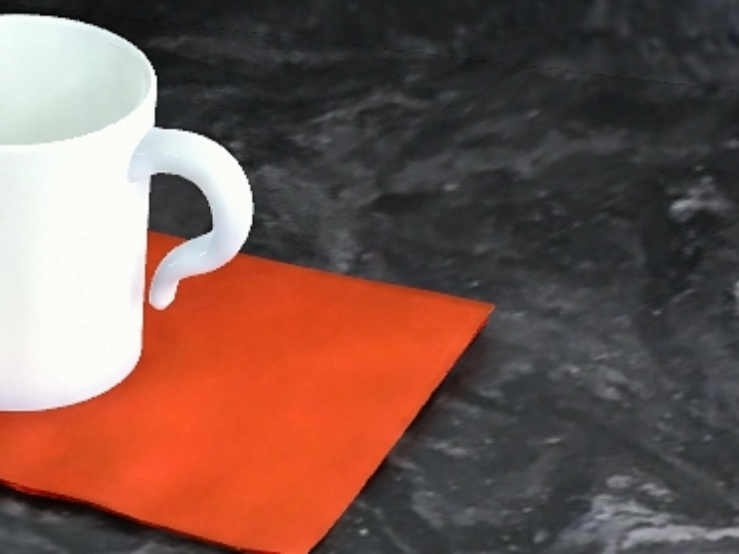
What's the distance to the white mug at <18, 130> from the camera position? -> 1.125 m
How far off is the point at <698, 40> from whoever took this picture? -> 1.257 m
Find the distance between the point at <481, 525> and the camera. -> 1.064 m
